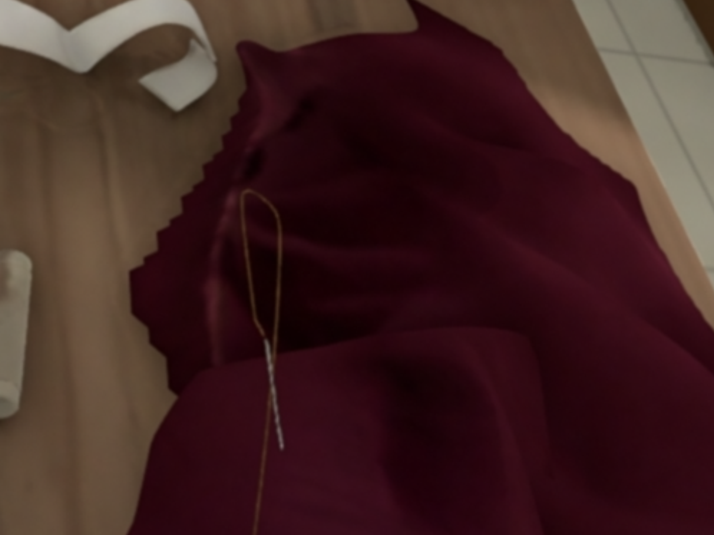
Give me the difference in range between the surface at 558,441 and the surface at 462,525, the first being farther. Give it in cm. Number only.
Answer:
6.1
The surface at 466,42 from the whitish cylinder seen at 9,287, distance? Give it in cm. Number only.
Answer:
25.2
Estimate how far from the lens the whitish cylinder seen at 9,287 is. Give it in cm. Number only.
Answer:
42.2
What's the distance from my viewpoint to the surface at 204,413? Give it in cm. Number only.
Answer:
38.5
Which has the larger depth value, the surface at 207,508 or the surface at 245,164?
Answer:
surface at 245,164
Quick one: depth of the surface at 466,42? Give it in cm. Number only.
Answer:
60.0
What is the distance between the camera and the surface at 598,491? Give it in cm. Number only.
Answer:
43.6
